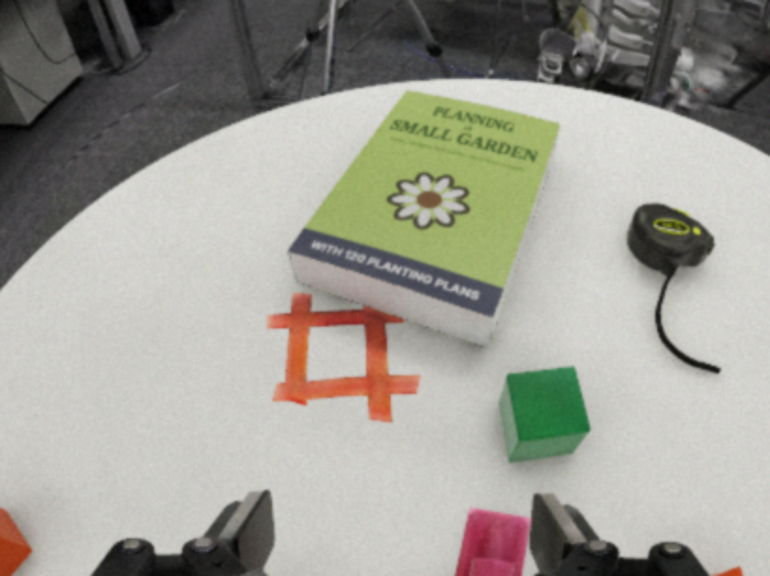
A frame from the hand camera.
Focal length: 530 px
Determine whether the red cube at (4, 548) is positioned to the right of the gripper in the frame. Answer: No.
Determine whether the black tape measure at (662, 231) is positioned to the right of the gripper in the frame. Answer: Yes.
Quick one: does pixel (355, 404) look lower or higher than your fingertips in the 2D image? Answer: Higher.
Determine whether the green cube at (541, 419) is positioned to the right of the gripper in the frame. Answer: Yes.
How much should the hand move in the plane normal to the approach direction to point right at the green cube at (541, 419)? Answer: Right: 9.0 cm and down: 1.7 cm.
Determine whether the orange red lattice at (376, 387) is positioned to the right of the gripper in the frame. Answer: No.
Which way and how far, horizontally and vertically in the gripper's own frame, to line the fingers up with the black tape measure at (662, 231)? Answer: Right: 23.3 cm and up: 11.3 cm.
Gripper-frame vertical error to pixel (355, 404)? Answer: Down: 2.3 cm.
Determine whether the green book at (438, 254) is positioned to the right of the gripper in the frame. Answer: Yes.
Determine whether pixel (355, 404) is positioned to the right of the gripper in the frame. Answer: No.
